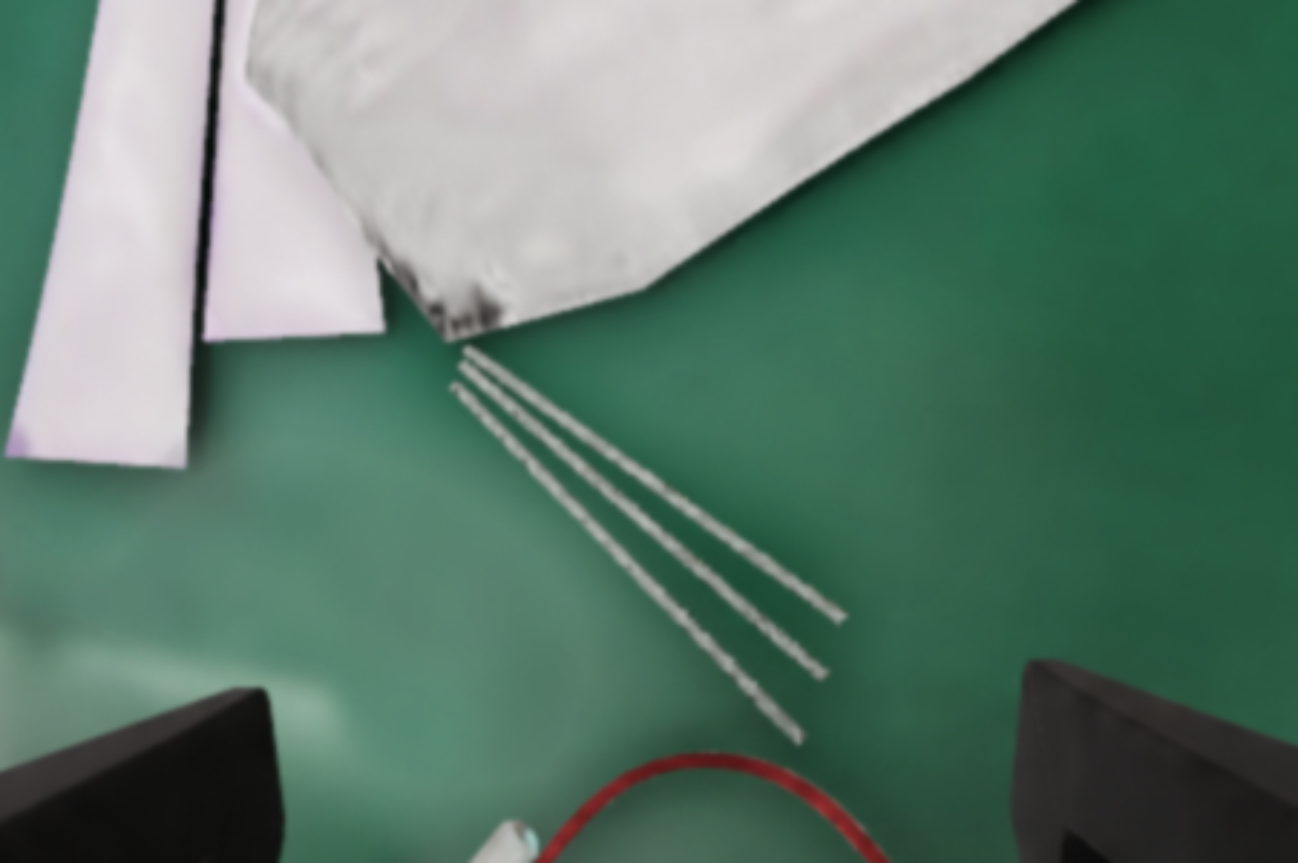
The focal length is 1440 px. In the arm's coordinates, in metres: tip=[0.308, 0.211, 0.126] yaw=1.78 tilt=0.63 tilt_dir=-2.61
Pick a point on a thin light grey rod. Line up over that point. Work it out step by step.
Thin light grey rod: pixel (784, 640)
Going straight down, the gripper lands at: (844, 756)
Gap right in the picture ~ -0.009 m
Gap up in the picture ~ 0.018 m
Picture right, in the arm's axes = (cos(yaw), sin(yaw)) = (cos(1.78), sin(1.78)) = (-0.208, 0.978)
Picture up, in the arm's axes = (-sin(yaw), cos(yaw)) = (-0.978, -0.208)
Move = gap right * picture right + gap up * picture up = -0.009 * (-0.208, 0.978) + 0.018 * (-0.978, -0.208) = (-0.016, -0.013) m
New position = tip + move = (0.308, 0.211) + (-0.016, -0.013) = (0.292, 0.198) m
Length of the move = sqrt((-0.016)**2 + (-0.013)**2) = 0.021 m
Lined up before the move (within 0.02 m)? 0.021 >= 0.02, so no
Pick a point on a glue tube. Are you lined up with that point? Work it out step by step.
Glue tube: pixel (283, 231)
Going straight down, the gripper lands at: (844, 756)
Gap right in the picture ~ -0.100 m
Gap up in the picture ~ 0.095 m
Picture right, in the arm's axes = (cos(yaw), sin(yaw)) = (cos(1.78), sin(1.78)) = (-0.208, 0.978)
Picture up, in the arm's axes = (-sin(yaw), cos(yaw)) = (-0.978, -0.208)
Move = gap right * picture right + gap up * picture up = -0.100 * (-0.208, 0.978) + 0.095 * (-0.978, -0.208) = (-0.072, -0.118) m
New position = tip + move = (0.308, 0.211) + (-0.072, -0.118) = (0.236, 0.093) m
Length of the move = sqrt((-0.072)**2 + (-0.118)**2) = 0.138 m
Lined up (within 0.02 m)? 0.138 >= 0.02, so no
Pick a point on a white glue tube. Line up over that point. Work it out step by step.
White glue tube: pixel (107, 306)
Going straight down, the gripper lands at: (844, 756)
Gap right in the picture ~ -0.137 m
Gap up in the picture ~ 0.083 m
Picture right, in the arm's axes = (cos(yaw), sin(yaw)) = (cos(1.78), sin(1.78)) = (-0.208, 0.978)
Picture up, in the arm's axes = (-sin(yaw), cos(yaw)) = (-0.978, -0.208)
Move = gap right * picture right + gap up * picture up = -0.137 * (-0.208, 0.978) + 0.083 * (-0.978, -0.208) = (-0.053, -0.151) m
New position = tip + move = (0.308, 0.211) + (-0.053, -0.151) = (0.255, 0.060) m
Length of the move = sqrt((-0.053)**2 + (-0.151)**2) = 0.160 m
Lined up before the move (within 0.02 m)? 0.160 >= 0.02, so no
